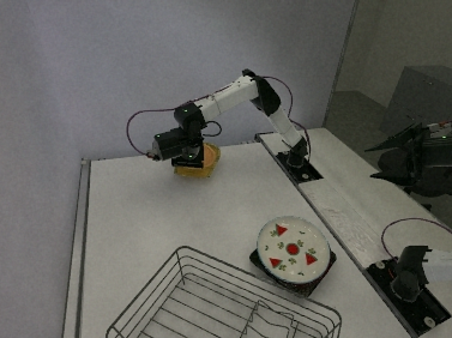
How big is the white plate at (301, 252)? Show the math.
True size ≈ 20.2 cm
Edge pixels: (266, 223), (320, 276)
Apparent size = √((320 − 266)² + (276 − 223)²) = 76 px
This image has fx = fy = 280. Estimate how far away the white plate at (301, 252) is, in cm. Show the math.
Depth = focal length × true size / apparent size = 280 × 20.2 / 76 = 74.4 cm
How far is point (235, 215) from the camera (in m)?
0.93
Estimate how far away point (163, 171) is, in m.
1.06
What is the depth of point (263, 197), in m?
1.02
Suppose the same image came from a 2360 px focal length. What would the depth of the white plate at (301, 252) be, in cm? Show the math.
Depth = focal length × true size / apparent size = 2360 × 20.2 / 76 = 627.3 cm
